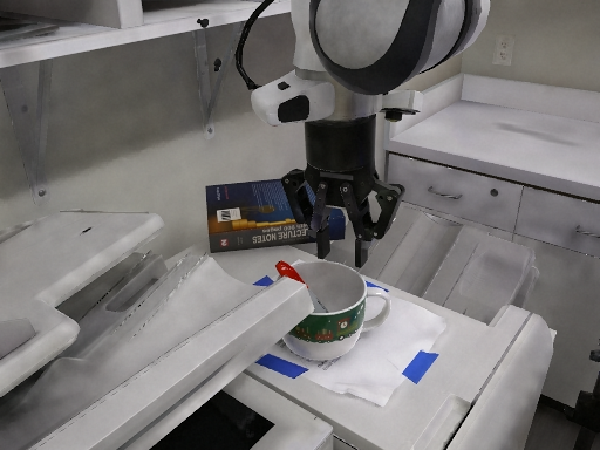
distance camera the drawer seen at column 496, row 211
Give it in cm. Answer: ~171.3 centimetres.
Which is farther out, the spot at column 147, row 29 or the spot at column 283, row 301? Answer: The spot at column 147, row 29.
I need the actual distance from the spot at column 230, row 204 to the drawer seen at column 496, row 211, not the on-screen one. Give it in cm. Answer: ~100.1 centimetres.
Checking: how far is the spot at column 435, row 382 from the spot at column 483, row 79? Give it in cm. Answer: ~174.5 centimetres.
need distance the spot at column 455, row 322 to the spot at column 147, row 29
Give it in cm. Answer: ~56.4 centimetres.
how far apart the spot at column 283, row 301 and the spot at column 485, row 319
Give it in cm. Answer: ~50.4 centimetres.
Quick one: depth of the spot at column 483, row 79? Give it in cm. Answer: ~216.4 centimetres.
